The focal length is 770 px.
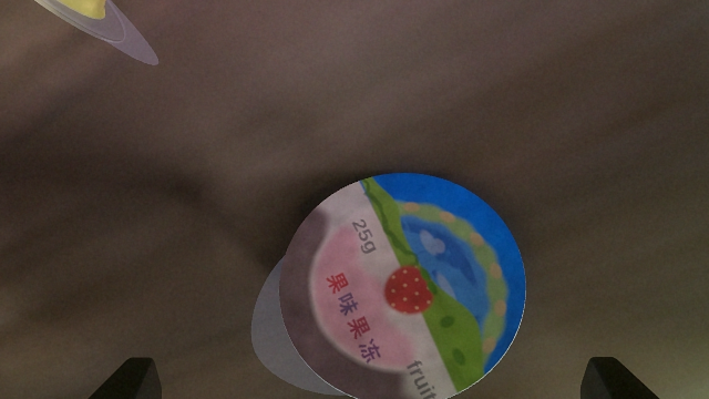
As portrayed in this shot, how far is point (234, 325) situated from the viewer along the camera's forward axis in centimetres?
20.3

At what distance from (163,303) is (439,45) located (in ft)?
0.33

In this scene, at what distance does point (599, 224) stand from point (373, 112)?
58 millimetres

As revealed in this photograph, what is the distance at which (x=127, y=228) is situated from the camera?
0.18 meters

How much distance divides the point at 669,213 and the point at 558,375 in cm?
6.0

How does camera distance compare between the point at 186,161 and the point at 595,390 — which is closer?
the point at 595,390

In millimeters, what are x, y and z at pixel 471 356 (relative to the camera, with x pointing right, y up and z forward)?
(22, -30, 146)

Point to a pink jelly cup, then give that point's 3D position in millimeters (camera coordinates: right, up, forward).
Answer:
(406, 249), at (10, -10, 157)

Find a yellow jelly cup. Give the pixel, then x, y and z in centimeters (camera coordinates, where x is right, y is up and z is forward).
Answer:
(109, 24), at (-3.8, 2.7, 11.9)

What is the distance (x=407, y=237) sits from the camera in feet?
0.52

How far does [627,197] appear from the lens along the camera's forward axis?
0.17 metres

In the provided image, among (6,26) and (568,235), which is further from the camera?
(568,235)

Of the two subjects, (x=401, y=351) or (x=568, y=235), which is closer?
(x=401, y=351)

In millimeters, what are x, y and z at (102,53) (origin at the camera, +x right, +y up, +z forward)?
(-50, 29, 153)

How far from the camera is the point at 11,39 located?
152mm

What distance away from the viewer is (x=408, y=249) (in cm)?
15.7

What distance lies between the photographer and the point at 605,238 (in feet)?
0.57

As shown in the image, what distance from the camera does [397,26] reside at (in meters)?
0.14

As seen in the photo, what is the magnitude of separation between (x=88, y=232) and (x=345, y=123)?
0.07 metres
